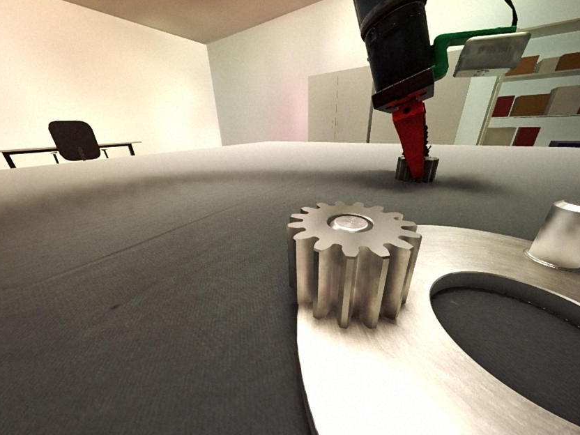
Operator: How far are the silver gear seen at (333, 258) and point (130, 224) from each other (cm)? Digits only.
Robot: 16.3
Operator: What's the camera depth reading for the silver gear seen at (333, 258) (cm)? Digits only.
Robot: 5.9
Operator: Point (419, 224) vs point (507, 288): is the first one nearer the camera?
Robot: no
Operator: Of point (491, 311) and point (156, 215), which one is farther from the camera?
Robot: point (156, 215)
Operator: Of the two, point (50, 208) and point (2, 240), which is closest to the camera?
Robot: point (2, 240)
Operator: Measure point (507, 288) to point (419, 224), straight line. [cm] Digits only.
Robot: 6.5
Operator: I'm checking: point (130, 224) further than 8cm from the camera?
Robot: yes
